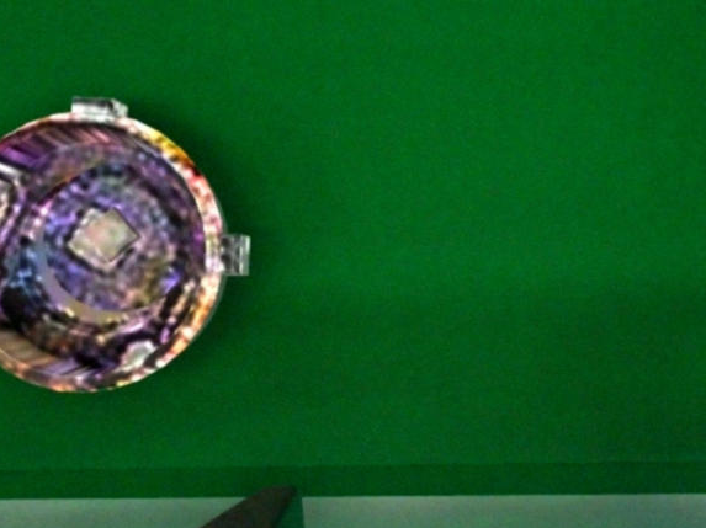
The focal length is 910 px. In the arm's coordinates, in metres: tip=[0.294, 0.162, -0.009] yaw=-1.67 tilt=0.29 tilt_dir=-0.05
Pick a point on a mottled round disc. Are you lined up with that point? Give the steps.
Mottled round disc: pixel (120, 228)
Going straight down, the gripper lands at: (519, 477)
Error right in the image ≈ -0.055 m
Error up in the image ≈ 0.038 m
Image right, in the arm's axes = (cos(yaw), sin(yaw)) = (cos(-1.67), sin(-1.67)) = (-0.099, -0.995)
Image up, in the arm's axes = (-sin(yaw), cos(yaw)) = (0.995, -0.099)
Move = error right * image right + error up * image up = -0.055 * (-0.099, -0.995) + 0.038 * (0.995, -0.099) = (0.043, 0.051) m
New position = tip + move = (0.294, 0.162) + (0.043, 0.051) = (0.337, 0.213) m
Length of the move = sqrt(0.043^2 + 0.051^2) = 0.067 m
Lined up (within 0.02 m)? 0.067 >= 0.02, so no
